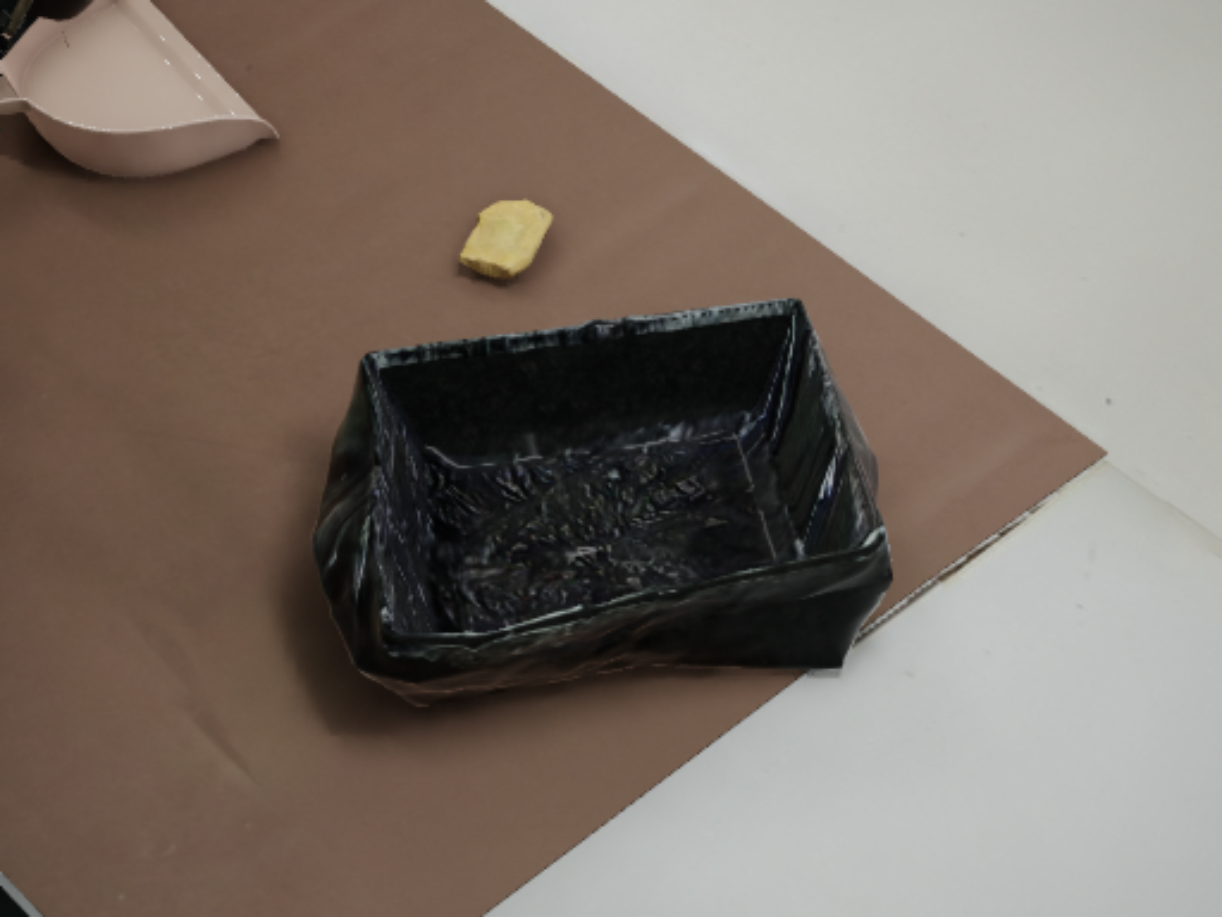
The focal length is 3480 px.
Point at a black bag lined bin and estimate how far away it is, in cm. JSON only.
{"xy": [566, 466], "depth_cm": 243.7}
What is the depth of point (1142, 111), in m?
2.715
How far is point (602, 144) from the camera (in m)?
2.695
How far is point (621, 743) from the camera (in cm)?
230.4
